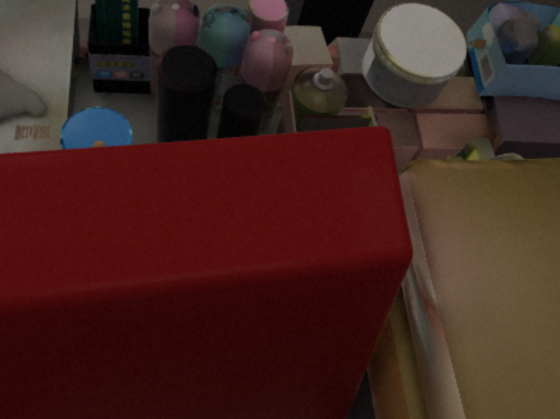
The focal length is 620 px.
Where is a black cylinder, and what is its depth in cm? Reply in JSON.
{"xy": [240, 105], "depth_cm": 66.6}
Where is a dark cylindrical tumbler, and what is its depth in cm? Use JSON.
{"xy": [190, 90], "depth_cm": 63.4}
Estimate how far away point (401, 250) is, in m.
0.39
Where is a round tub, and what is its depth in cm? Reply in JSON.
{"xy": [392, 94], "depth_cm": 80.5}
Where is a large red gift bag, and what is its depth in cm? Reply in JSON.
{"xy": [95, 350], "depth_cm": 38.0}
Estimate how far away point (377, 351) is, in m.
0.50
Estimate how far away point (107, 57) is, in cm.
75.8
